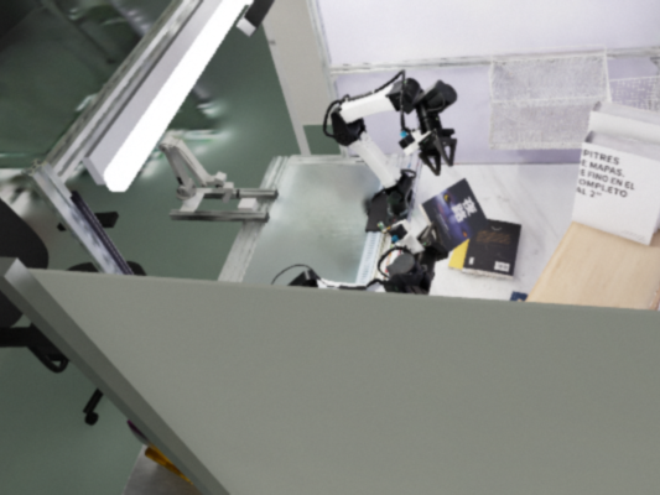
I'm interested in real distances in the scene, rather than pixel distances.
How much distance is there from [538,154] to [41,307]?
5.768 ft

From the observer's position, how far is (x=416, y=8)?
175.5 centimetres

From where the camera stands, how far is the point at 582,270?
118.6 cm

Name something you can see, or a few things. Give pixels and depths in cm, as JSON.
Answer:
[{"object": "white book", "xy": [616, 201], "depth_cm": 116.7}, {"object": "black book", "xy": [495, 245], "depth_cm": 178.0}, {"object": "white mesh basket", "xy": [567, 97], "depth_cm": 176.5}, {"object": "dark book", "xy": [452, 215], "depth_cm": 154.8}]

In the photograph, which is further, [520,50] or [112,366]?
[520,50]

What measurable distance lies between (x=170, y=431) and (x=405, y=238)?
69.2cm

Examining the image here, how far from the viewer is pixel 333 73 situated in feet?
6.435

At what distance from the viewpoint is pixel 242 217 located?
2097 millimetres

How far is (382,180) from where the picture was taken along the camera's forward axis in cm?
186.9

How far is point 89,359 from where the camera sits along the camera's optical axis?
85.1 cm

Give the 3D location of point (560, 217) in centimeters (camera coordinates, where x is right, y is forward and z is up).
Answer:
(72.0, 184.4, 9.5)

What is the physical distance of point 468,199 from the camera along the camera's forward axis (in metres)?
1.603

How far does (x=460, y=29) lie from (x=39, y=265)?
1902mm

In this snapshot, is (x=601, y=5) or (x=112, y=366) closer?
(x=112, y=366)

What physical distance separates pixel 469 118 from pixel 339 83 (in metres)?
0.464

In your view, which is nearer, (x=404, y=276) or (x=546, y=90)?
(x=404, y=276)

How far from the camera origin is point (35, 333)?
2047 millimetres

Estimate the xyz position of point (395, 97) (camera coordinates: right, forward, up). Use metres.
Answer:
(0.179, 1.594, 0.411)
